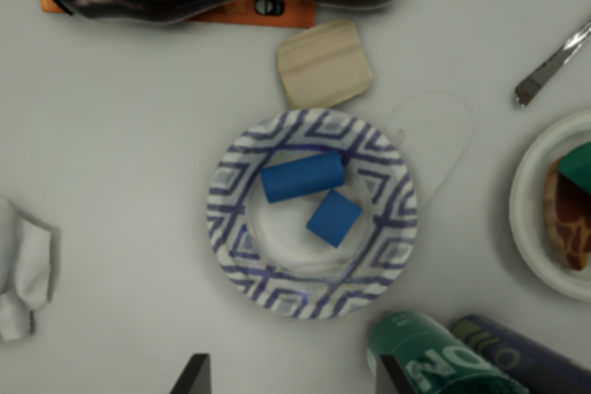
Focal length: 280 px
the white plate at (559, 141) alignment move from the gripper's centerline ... Right 21.1 cm / up 11.0 cm
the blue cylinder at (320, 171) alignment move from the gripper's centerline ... Right 1.9 cm / up 8.5 cm
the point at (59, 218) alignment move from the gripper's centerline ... Left 19.7 cm / up 4.8 cm
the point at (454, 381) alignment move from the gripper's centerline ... Right 7.8 cm / down 2.0 cm
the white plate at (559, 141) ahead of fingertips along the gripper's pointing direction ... 12.3 cm
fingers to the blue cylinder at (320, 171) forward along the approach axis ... 10.1 cm
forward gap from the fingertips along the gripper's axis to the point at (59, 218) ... 12.8 cm
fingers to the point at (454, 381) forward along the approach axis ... 2.0 cm
